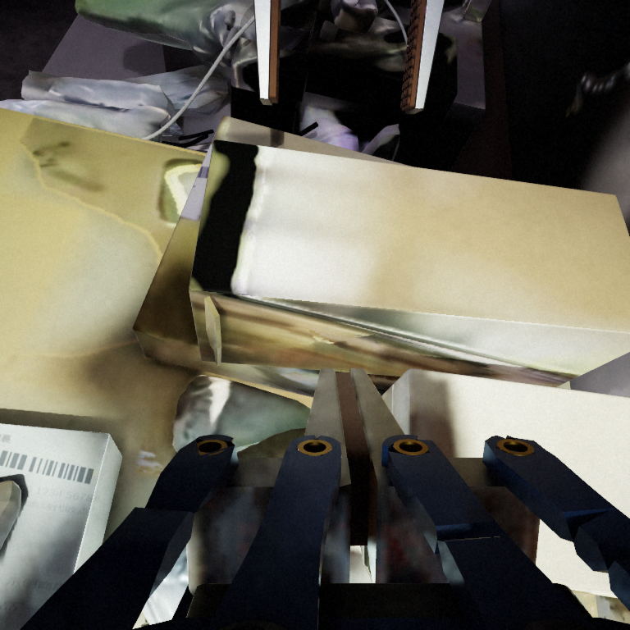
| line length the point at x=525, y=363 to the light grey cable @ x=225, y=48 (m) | 0.406 |
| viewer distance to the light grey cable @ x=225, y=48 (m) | 0.451 |
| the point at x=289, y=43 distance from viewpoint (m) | 0.634 |
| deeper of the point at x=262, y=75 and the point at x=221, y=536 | point at x=262, y=75 |
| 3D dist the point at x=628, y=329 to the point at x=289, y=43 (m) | 0.601 |
